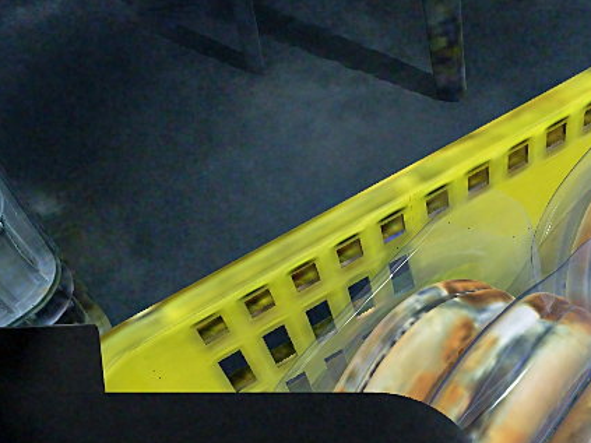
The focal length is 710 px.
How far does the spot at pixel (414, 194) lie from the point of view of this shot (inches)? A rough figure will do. Looks like 14in.
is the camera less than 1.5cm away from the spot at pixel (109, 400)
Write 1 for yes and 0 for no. 0
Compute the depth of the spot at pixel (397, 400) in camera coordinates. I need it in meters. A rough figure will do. The spot at pixel (397, 400) sits about 0.04m away.
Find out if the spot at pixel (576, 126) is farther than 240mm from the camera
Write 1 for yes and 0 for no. 1
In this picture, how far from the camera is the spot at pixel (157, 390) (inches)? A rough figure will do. 14in or so.
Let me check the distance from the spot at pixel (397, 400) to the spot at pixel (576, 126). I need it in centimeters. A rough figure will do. Estimated: 37cm.
